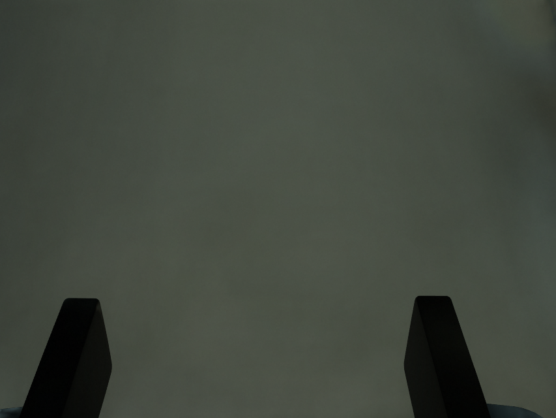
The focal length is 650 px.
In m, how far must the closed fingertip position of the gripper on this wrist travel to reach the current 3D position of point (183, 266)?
0.10

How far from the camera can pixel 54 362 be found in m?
0.12

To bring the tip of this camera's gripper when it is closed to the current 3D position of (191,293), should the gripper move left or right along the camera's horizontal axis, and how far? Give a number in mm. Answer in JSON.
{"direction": "left", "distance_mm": 27}

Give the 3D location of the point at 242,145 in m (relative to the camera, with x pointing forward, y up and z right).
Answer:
(0.255, 0.025, -0.014)

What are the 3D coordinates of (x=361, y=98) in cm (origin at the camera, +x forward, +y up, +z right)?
(26.6, 4.5, 3.4)

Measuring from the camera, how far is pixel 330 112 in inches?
10.32

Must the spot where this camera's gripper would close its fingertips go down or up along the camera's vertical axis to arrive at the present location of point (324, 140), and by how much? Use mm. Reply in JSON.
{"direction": "up", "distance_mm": 50}

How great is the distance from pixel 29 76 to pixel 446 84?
175 mm

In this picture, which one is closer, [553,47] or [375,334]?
[375,334]

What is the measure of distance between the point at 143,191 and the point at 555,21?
0.20 meters

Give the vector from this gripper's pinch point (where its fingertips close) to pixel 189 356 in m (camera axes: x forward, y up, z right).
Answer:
(0.082, -0.029, -0.027)

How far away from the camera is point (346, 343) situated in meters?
0.23

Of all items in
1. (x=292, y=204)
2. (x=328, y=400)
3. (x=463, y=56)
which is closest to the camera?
(x=328, y=400)

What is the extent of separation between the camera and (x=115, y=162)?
25.1 cm

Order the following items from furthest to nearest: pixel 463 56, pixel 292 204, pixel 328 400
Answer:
pixel 463 56
pixel 292 204
pixel 328 400

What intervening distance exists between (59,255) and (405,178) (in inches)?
5.27

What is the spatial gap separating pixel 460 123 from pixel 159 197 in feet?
0.41

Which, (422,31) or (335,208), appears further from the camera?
(422,31)

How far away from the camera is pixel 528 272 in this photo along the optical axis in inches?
9.59

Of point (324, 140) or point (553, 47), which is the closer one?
point (324, 140)

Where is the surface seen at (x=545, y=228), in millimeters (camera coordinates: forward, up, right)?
(253, -7, 104)

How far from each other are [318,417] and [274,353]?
0.086ft

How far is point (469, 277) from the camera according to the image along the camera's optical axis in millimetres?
240

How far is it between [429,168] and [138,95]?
4.75 inches

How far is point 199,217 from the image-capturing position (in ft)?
0.80

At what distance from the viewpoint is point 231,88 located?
0.870 feet

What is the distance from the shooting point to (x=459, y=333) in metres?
0.12
